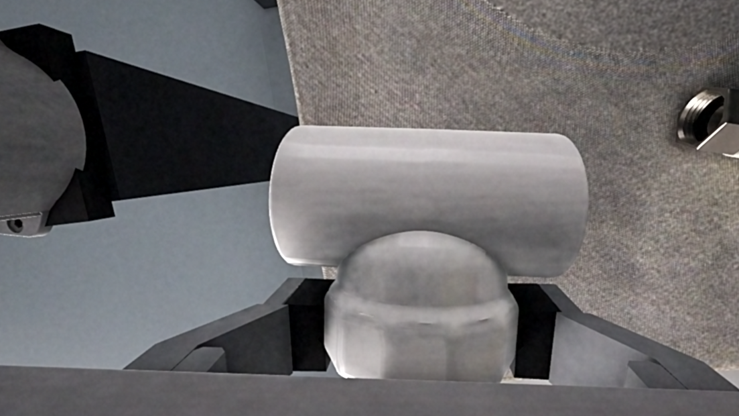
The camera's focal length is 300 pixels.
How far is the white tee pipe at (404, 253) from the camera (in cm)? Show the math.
True span ≈ 6.3 cm
Opposite edges: (278, 249), (575, 259)
Span in the image = √((575 - 278)² + (259 - 249)²) = 297 px
Distance from the camera = focal length × true span / span in the image = 300 × 6.3 / 297 = 6.4 cm
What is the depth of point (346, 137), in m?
0.07
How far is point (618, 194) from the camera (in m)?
0.14
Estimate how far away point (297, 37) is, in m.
0.14
